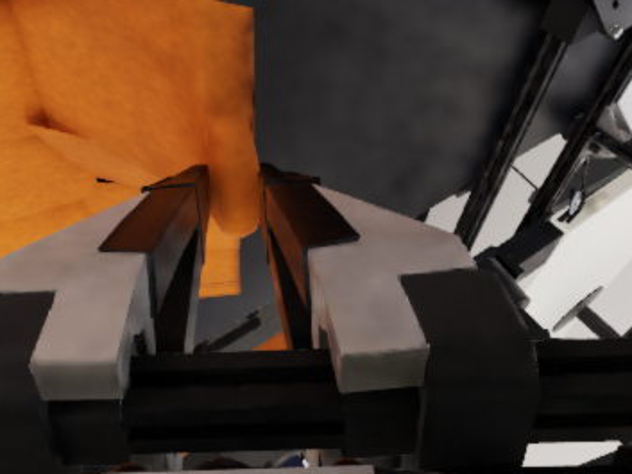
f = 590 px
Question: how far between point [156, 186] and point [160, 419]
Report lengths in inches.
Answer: 2.5in

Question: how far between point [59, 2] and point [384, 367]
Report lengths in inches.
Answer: 5.5in

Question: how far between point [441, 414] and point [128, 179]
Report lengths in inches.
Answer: 8.4in

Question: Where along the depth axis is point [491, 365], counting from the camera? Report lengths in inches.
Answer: 3.3in

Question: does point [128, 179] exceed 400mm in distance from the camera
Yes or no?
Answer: no

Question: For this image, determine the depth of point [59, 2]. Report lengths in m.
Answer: 0.157m

